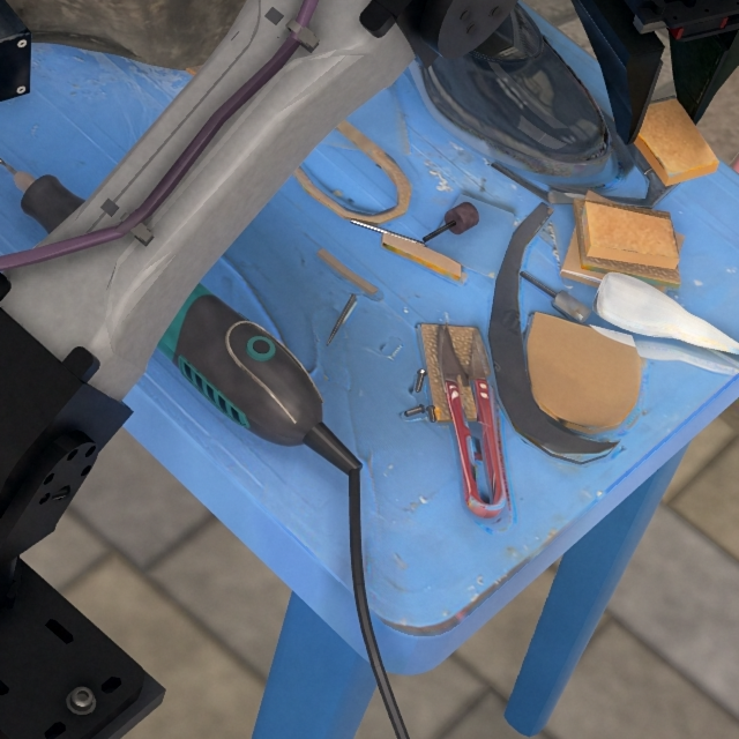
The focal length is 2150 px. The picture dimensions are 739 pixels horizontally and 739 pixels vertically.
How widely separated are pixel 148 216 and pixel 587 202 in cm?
43.6

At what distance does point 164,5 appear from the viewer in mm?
1208

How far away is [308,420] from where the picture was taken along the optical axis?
3.506ft

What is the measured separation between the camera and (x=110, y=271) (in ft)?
2.871

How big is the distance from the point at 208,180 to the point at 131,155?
0.036 metres

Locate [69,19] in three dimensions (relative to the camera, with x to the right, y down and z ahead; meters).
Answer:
(-0.170, -0.199, 1.220)

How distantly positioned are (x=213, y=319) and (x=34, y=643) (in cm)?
20.6

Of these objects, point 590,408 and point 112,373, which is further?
point 590,408

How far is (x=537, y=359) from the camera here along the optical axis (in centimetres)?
117.6

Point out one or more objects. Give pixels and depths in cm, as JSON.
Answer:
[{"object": "orange block", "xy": [674, 137], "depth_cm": 120.4}, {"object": "black curved strip", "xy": [544, 424], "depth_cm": 114.8}, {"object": "red thread snips", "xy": [491, 458], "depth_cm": 111.8}, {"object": "power cord", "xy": [396, 717], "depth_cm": 100.9}]

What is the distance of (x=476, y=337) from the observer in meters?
1.178

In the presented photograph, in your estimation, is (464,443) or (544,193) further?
(544,193)

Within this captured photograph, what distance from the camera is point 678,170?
3.899ft

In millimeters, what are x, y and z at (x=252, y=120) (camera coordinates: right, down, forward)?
(-48, -101, 877)

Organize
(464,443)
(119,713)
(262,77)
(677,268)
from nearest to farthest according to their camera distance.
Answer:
1. (262,77)
2. (119,713)
3. (464,443)
4. (677,268)

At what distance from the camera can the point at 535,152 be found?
126.9 centimetres

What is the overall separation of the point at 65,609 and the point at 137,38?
0.392 m

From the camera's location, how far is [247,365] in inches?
42.06
